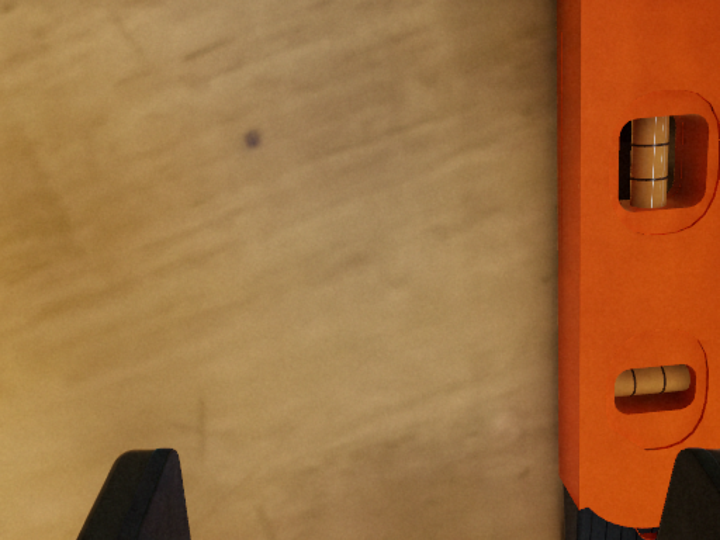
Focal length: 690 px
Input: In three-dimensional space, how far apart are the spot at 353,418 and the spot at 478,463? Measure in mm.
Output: Taking depth into account, the spot at 353,418 and the spot at 478,463 are 40 millimeters apart.
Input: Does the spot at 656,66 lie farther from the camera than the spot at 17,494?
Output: no
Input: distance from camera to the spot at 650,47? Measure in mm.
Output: In camera coordinates, the spot at 650,47 has a depth of 158 millimeters.
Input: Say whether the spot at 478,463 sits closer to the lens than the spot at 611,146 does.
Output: no
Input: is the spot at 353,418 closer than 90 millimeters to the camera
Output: no
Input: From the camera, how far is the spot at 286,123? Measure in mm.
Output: Looking through the camera, the spot at 286,123 is about 176 millimeters away.
